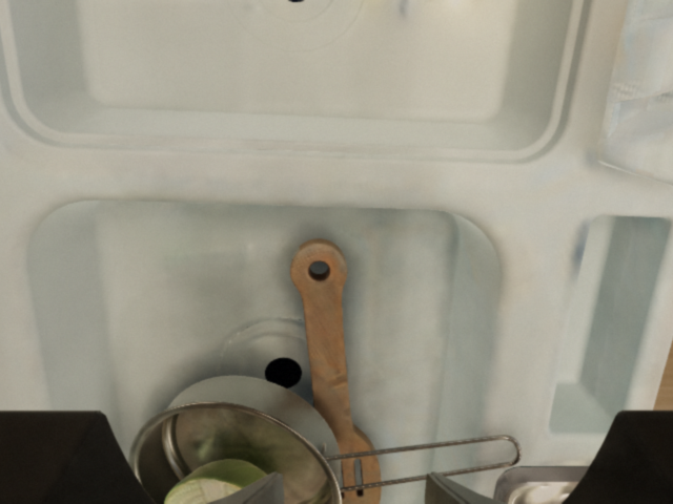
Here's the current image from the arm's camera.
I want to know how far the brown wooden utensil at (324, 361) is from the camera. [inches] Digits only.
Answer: 10.5
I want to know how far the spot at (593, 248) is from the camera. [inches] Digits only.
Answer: 9.4
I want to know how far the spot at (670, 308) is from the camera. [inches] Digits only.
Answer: 8.1
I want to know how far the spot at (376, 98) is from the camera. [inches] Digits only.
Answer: 8.9
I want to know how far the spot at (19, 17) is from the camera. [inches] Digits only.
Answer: 6.8
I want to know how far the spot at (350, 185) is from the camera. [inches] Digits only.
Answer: 7.3
